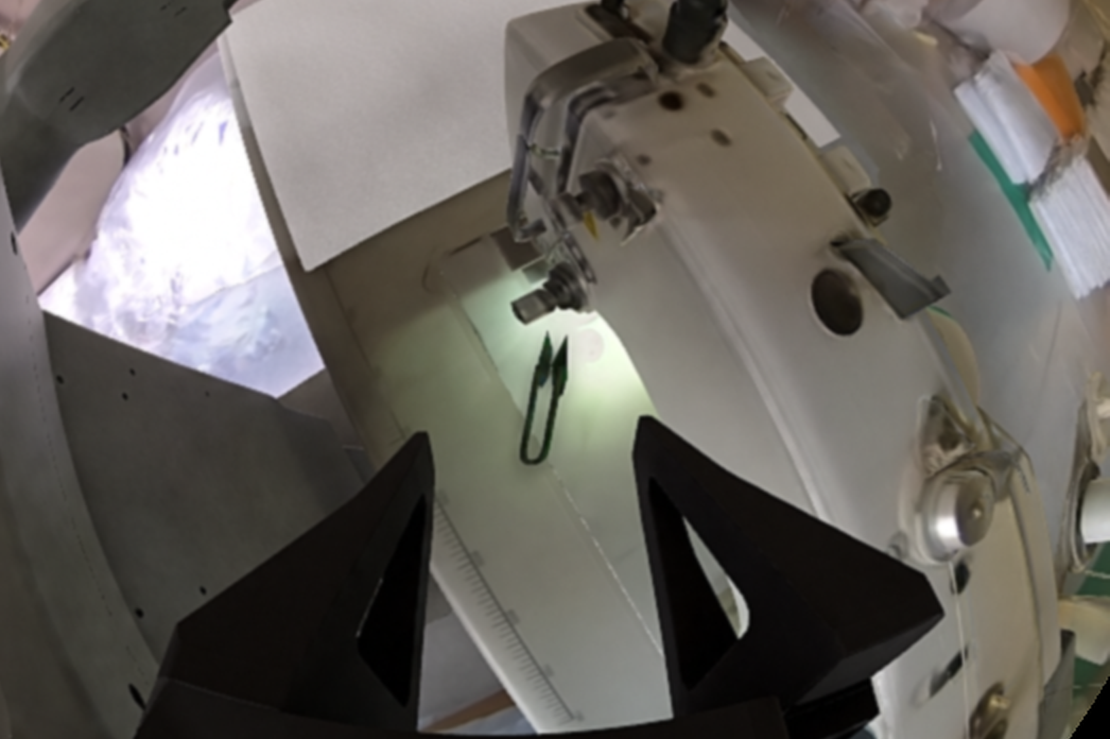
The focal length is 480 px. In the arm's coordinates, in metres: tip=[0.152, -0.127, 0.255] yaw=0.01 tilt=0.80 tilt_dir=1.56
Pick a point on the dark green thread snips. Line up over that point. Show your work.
Dark green thread snips: pixel (562, 361)
Going straight down, the gripper lands at: (516, 454)
Error right in the picture ≈ 0.036 m
Error up in the picture ≈ 0.064 m
Picture right, in the arm's axes = (cos(yaw), sin(yaw)) = (cos(0.01), sin(0.01)) = (1.000, 0.010)
Picture up, in the arm's axes = (-sin(yaw), cos(yaw)) = (-0.010, 1.000)
Move = error right · picture right + error up · picture up = 0.036 · (1.000, 0.010) + 0.064 · (-0.010, 1.000) = (0.035, 0.064) m
Target = tip + move = (0.152, -0.127) + (0.035, 0.064) = (0.187, -0.063) m
Distance to move = √(0.035² + 0.064²) = 0.073 m
Lined up before the move (within 0.02 m)? 0.073 ≥ 0.02, so no
